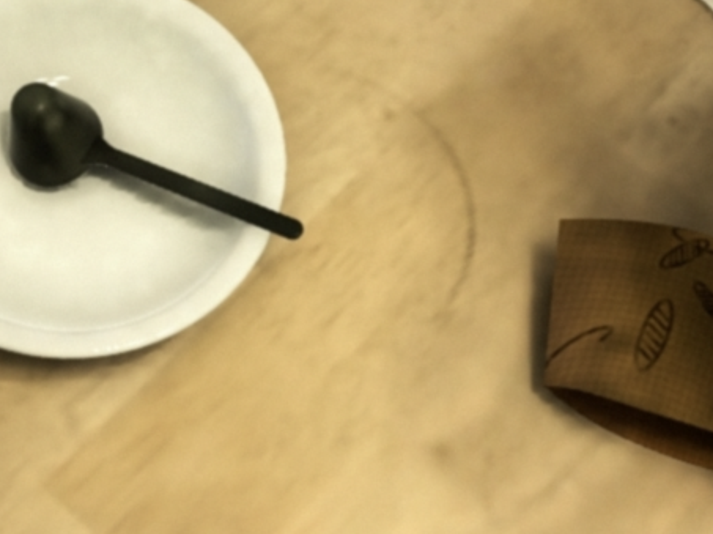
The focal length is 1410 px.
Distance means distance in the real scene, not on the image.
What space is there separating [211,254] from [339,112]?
8.6 cm

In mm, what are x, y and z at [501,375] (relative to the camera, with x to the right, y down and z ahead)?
(51, 38, 497)

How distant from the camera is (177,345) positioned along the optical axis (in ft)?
1.59

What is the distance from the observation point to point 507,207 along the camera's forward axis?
526 millimetres

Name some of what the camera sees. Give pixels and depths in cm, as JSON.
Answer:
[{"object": "black scoop", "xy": [52, 118], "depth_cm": 47.2}]

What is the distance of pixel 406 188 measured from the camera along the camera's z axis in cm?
52.3

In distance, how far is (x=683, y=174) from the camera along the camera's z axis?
54.3 cm

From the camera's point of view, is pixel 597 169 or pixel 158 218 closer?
pixel 158 218

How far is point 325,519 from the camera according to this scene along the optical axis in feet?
1.53

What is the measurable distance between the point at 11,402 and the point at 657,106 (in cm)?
26.9

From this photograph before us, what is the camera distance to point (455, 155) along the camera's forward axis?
1.746ft

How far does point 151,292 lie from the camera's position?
1.569ft

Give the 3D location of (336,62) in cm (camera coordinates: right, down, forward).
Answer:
(-0.8, -7.9, 54.2)

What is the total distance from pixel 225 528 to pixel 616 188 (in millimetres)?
197

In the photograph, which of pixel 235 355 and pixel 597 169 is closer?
pixel 235 355

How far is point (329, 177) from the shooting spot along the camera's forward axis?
52.1cm

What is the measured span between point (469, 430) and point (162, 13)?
180 mm
